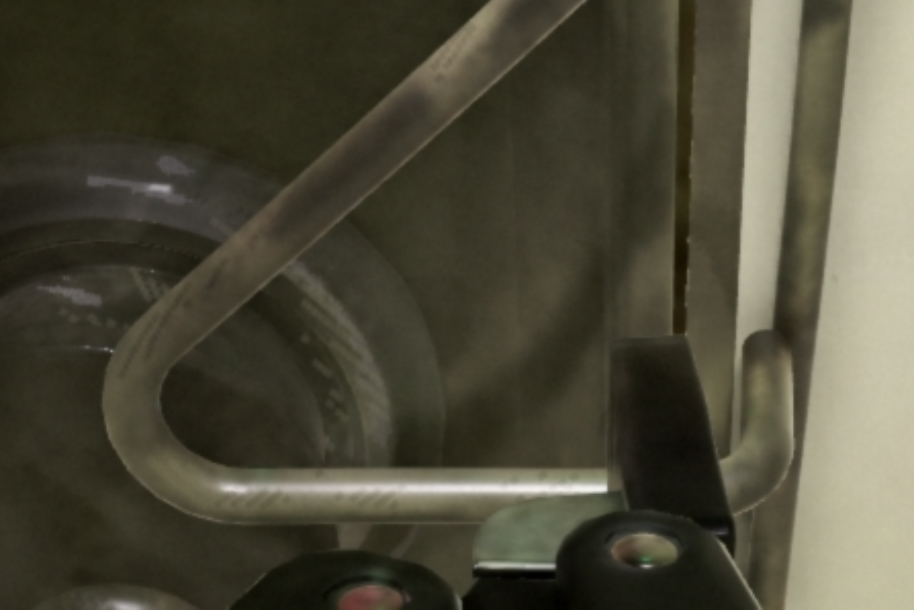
Would you say the spot at (62, 111) is left or right of the gripper?
It's left for the spot at (62, 111).
How far does the hand have to reach forward to get level with the spot at (62, 111), in inches? No need to be exact.
4 inches in the pointing direction.
